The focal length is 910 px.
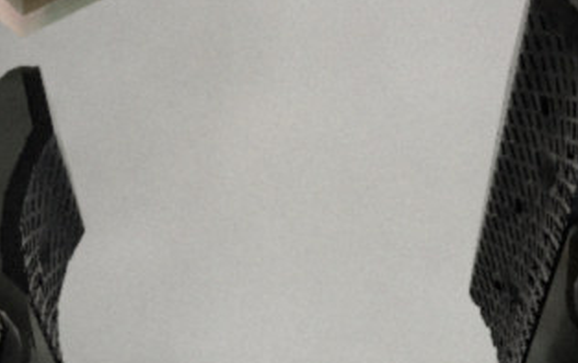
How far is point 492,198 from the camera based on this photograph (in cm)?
12.2

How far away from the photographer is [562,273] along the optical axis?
9.0 cm

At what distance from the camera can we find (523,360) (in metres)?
0.111

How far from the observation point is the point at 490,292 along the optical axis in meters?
0.134

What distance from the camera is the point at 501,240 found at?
12.4 cm

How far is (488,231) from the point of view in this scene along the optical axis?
127 millimetres
